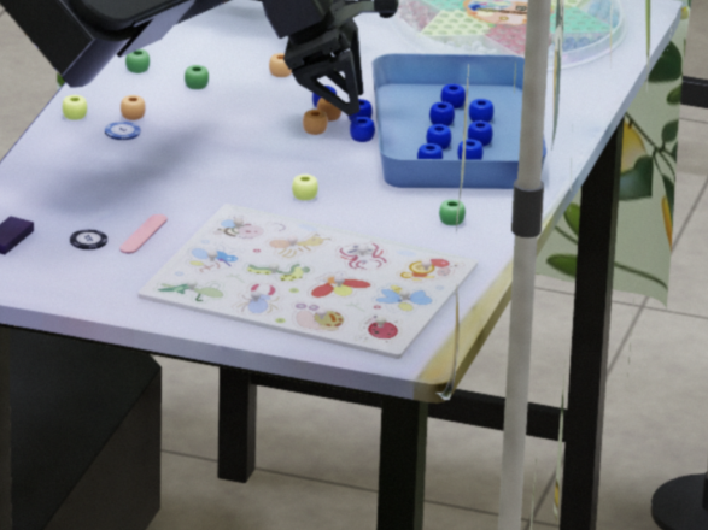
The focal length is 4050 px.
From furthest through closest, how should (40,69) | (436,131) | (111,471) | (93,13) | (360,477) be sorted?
(40,69) > (360,477) > (111,471) > (436,131) > (93,13)

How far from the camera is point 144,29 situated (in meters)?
4.248

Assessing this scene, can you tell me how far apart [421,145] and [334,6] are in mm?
181

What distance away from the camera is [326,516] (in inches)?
204.97

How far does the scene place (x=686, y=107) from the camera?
6.274 m

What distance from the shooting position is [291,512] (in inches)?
205.17

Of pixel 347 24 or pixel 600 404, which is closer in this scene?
pixel 347 24

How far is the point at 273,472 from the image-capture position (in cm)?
529.5

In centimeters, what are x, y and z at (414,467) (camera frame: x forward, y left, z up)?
(414.8, -6.2, -20.8)

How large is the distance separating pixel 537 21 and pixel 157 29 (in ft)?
2.216

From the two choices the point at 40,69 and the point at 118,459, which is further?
the point at 40,69

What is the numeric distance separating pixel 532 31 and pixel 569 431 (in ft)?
4.643

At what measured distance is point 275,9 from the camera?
14.461ft

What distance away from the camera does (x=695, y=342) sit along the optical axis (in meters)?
5.629

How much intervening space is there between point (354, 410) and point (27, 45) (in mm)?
1213

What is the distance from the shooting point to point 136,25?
421.7 cm

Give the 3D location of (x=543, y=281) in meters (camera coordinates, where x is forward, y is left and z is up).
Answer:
(5.771, -0.270, -0.023)
